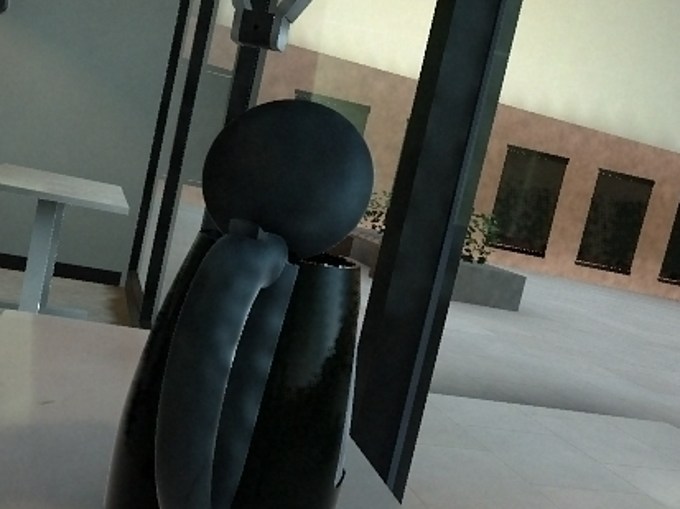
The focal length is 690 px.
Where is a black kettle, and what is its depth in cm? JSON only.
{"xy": [237, 415], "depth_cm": 39.9}
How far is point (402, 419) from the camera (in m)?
0.81
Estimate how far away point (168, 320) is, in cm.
44.1
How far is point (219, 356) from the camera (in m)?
0.34
